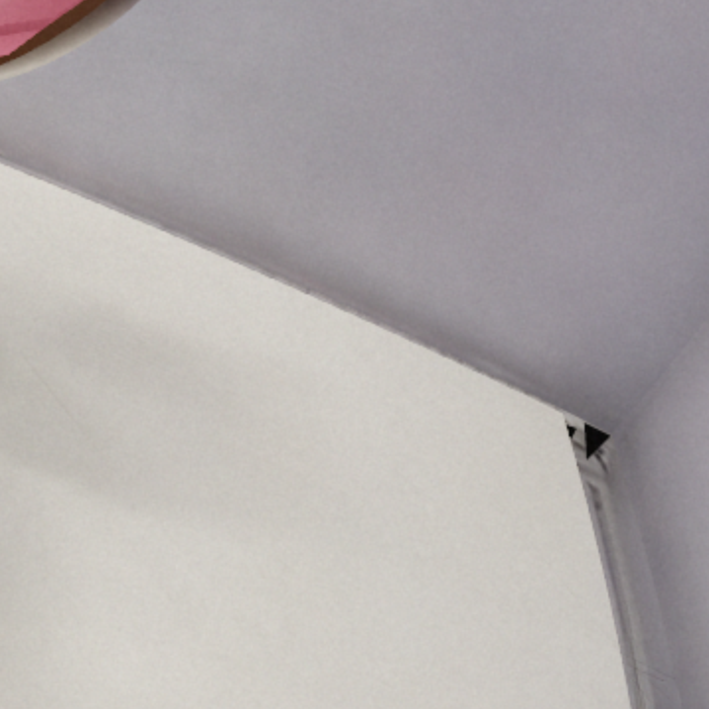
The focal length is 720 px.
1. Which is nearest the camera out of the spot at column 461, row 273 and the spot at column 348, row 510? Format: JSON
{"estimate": "spot at column 348, row 510"}
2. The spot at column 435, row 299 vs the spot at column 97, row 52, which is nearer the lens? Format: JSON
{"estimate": "spot at column 97, row 52"}
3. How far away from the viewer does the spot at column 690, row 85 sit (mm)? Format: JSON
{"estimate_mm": 445}
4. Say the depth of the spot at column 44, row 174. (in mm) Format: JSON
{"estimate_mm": 512}
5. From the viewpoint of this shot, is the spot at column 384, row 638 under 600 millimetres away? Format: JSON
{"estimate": true}
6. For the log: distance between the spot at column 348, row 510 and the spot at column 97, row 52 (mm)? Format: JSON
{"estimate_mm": 360}
